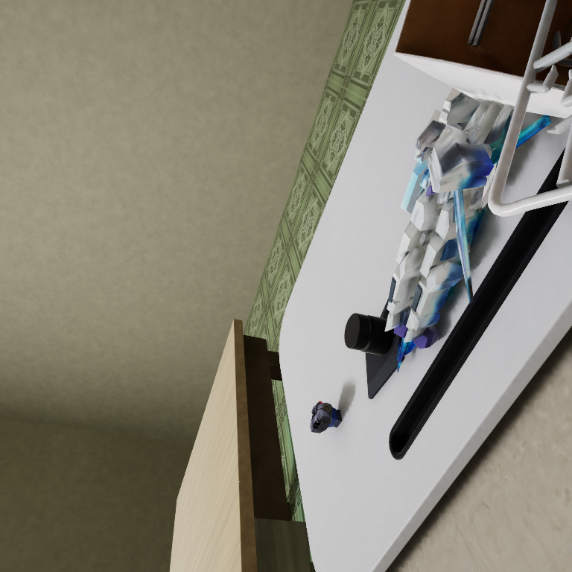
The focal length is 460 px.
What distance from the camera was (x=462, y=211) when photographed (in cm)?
24.8

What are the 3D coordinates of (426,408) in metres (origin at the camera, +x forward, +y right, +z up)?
(0.323, 0.098, -0.086)

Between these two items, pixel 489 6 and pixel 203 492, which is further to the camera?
pixel 203 492

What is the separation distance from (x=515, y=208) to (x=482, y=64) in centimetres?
16.3

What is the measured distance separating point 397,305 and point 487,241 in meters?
0.07

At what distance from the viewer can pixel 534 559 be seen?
0.782 ft

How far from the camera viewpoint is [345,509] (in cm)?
38.2

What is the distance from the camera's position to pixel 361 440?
38.2 cm

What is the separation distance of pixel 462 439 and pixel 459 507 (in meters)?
0.06

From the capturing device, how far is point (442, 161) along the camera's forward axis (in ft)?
0.78

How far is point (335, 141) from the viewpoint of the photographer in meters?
1.63

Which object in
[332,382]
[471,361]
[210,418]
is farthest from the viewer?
[210,418]

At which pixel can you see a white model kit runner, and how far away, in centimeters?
[538, 65], 15.5 centimeters

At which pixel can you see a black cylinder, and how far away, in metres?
(380, 342), 0.359 metres

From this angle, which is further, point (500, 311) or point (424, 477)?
point (424, 477)

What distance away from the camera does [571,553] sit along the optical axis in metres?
0.22

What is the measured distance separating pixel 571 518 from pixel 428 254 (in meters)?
0.16

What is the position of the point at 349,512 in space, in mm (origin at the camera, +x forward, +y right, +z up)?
(376, 52, -185)

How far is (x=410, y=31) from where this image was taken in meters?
0.24
